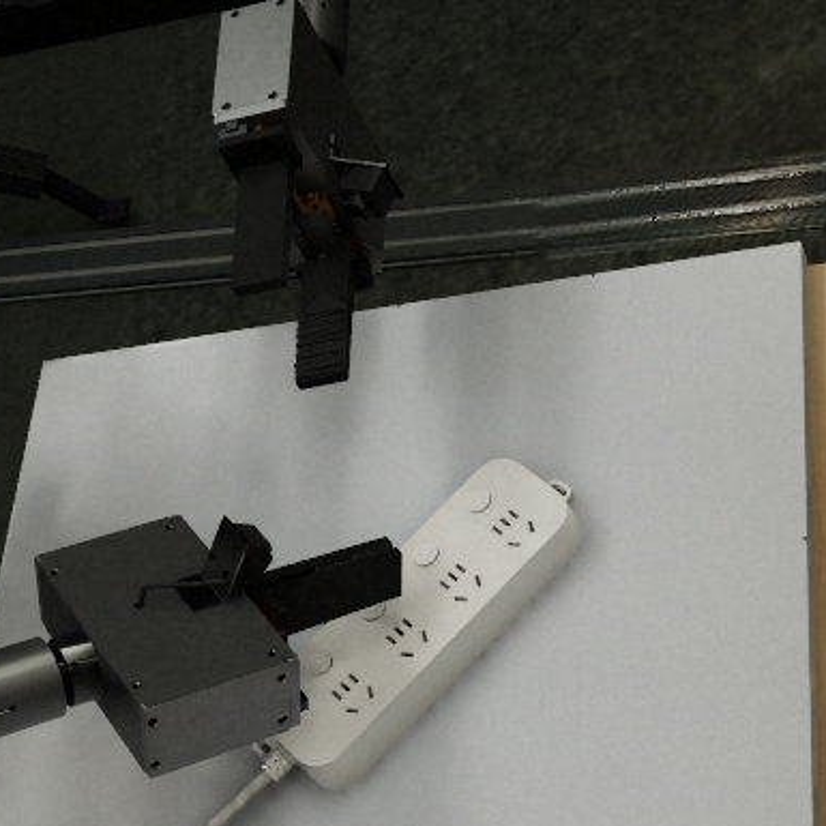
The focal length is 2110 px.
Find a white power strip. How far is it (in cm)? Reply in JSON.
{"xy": [400, 668], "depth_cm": 113.1}
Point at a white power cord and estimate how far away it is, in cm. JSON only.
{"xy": [230, 809], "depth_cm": 113.5}
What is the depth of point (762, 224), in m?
2.051
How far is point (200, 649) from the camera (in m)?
1.036
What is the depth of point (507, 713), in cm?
113.0
